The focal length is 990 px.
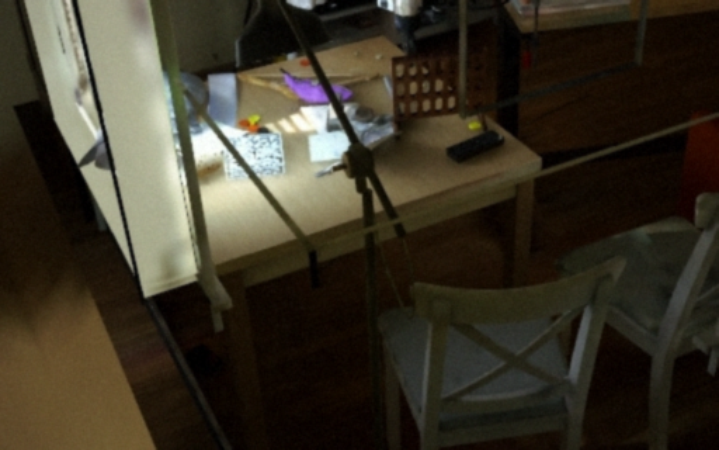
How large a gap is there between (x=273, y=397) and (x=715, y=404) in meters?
1.286

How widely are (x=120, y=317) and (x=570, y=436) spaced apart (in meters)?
1.649

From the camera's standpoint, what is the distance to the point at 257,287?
338.5 cm

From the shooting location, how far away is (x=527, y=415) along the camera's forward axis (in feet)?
7.270

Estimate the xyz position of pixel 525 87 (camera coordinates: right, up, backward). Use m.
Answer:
(0.753, 0.619, -4.469)

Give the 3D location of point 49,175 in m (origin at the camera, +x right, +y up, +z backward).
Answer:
(-1.272, 0.205, -4.058)

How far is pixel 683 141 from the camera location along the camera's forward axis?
144.87 inches

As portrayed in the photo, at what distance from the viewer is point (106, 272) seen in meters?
3.500

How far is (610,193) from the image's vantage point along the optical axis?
3.745 meters

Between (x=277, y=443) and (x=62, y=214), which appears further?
(x=62, y=214)

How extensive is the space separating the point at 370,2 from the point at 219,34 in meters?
0.743

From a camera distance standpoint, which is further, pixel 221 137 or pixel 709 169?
pixel 709 169

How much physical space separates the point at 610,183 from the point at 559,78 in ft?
2.935

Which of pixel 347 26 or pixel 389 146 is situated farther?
pixel 347 26

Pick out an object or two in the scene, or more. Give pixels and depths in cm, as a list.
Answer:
- brown game rack (406, 71): 257.2 cm
- white square panel (240, 145): 268.1 cm
- chair (469, 386): 210.6 cm

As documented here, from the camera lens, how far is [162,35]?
1.858 m

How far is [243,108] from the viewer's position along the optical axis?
2.877 m

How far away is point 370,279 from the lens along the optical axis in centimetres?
181.1
